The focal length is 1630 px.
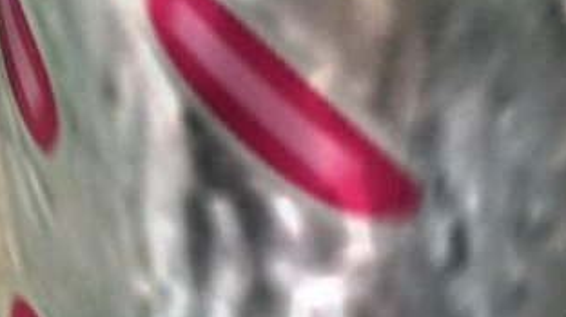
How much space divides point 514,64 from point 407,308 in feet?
0.069

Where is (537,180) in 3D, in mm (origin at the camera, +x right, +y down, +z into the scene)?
(22, 2, 137)

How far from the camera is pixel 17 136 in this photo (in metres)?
0.143

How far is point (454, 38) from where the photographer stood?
12.0 centimetres

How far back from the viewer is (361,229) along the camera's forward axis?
4.86 inches

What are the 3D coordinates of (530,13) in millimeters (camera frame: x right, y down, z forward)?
(19, -11, 126)

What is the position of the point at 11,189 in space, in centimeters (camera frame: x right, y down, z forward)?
(-2.4, 0.3, 14.8)

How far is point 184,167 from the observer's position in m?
0.124

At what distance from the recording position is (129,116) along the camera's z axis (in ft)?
0.413

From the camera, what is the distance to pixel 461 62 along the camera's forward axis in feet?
0.402

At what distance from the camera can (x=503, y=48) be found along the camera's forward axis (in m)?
0.126

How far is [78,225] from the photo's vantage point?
5.39 inches

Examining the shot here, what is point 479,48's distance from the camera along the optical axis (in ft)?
0.404
